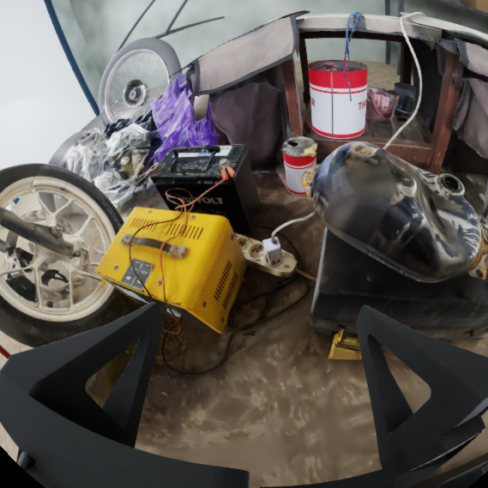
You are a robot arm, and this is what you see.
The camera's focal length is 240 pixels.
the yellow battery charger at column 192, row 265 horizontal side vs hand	left
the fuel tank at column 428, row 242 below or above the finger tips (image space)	above
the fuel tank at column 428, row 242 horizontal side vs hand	right
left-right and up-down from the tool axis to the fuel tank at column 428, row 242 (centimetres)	24.9 right / 5.1 down
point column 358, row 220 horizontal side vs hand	right
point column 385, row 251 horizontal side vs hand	right
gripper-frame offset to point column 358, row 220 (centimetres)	15.7 right / 4.8 down / 25.7 forward
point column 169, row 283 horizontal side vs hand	left
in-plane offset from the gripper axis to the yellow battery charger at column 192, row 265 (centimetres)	13.3 left / 16.0 down
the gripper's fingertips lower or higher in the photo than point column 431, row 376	higher
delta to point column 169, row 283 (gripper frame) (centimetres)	17.6 left / 18.6 down / 26.9 forward
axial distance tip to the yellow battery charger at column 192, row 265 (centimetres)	29.9
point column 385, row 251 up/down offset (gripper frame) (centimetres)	9.2 down
